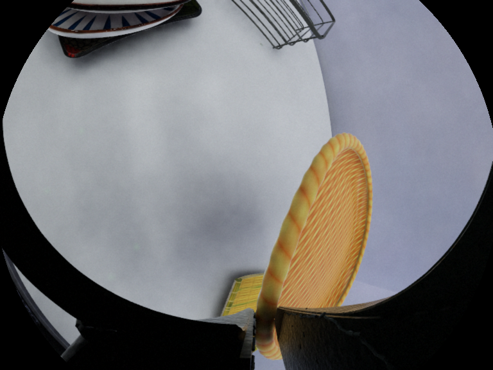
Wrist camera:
Counting only the direction the gripper points, the wire dish rack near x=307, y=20 is ahead of the jaw tips by 0.13 meters.
The horizontal offset in the image from the tool tip to the wire dish rack is 0.09 meters right.
In the gripper frame, the wire dish rack's up/down displacement from the approach line is 0.31 meters up.
